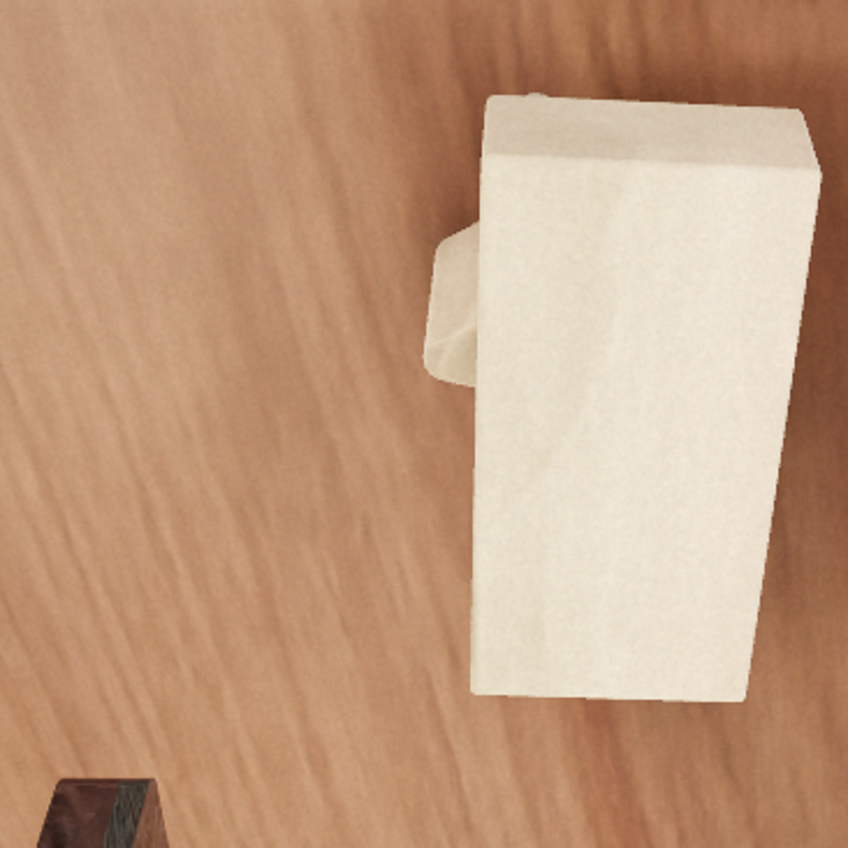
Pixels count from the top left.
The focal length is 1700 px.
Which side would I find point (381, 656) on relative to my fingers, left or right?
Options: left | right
left
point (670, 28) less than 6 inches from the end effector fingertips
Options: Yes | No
Yes
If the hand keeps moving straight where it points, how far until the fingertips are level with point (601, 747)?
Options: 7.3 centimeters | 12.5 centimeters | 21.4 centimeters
7.3 centimeters
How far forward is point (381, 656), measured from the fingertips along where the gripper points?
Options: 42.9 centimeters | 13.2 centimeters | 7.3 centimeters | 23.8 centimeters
7.3 centimeters
